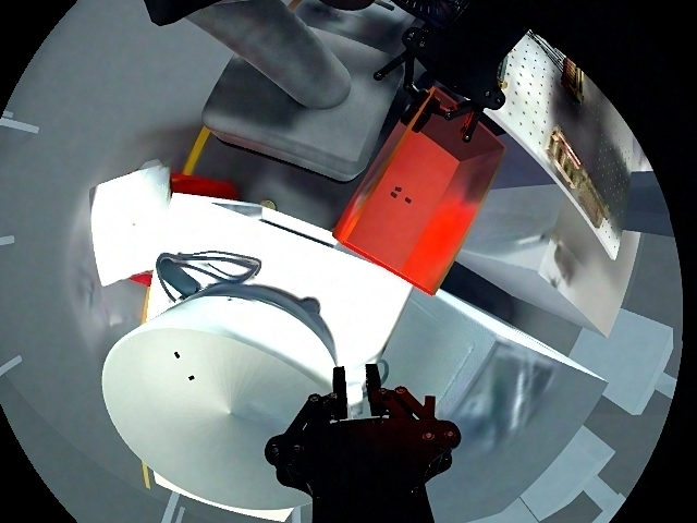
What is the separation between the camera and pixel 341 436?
101mm

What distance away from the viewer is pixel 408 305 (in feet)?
2.020

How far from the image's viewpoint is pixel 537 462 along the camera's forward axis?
1.500ft

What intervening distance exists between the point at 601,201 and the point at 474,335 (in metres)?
0.387

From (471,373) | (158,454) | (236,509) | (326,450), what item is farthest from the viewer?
(236,509)

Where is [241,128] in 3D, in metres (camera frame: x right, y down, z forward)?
(-0.317, -0.395, 0.652)

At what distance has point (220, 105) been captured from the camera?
0.625m

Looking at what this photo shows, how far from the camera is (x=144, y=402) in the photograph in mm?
223

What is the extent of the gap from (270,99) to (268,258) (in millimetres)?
602

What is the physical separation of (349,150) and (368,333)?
55.7 cm

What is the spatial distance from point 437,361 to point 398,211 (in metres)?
0.295

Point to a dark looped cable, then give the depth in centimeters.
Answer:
[185, 280], 28.0 centimeters

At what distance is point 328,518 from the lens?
0.060 meters

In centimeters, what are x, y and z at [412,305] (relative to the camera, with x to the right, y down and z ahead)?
(15.2, 10.5, 60.1)

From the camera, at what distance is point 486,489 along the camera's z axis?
43.0cm

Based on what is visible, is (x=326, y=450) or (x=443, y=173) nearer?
(x=326, y=450)

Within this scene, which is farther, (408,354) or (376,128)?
(376,128)

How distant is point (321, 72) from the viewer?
0.540m
